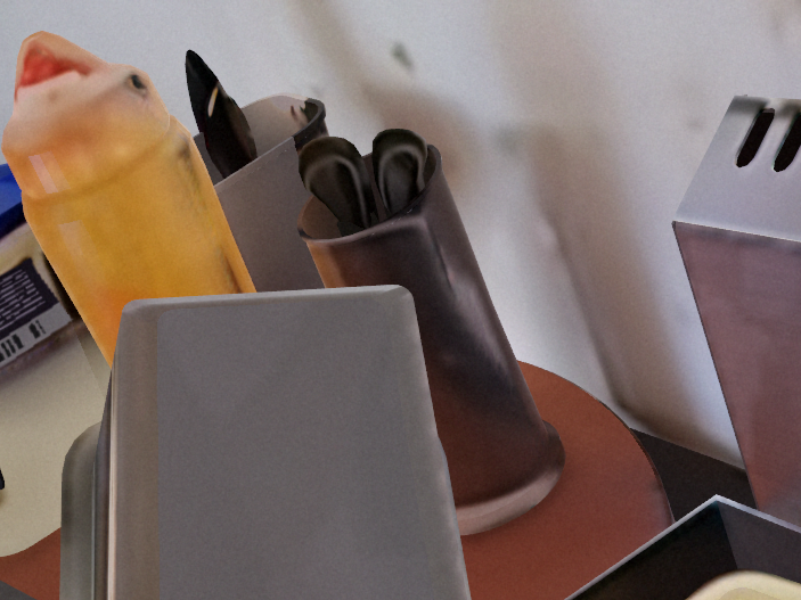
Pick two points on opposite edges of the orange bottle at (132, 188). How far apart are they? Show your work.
True size ≈ 7.7 cm
Endpoints: (36, 240), (200, 153)
Size in the image = √((200 - 36)² + (240 - 153)²) = 186 px
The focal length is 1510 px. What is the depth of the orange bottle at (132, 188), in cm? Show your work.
Distance from the camera = focal length × true size / size in the image = 1510 × 7.7 / 186 = 62.5 cm
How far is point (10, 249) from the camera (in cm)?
85.6
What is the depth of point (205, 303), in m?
0.243
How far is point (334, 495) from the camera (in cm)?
22.1
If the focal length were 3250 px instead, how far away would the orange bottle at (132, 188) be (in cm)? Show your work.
Distance from the camera = focal length × true size / size in the image = 3250 × 7.7 / 186 = 134.5 cm
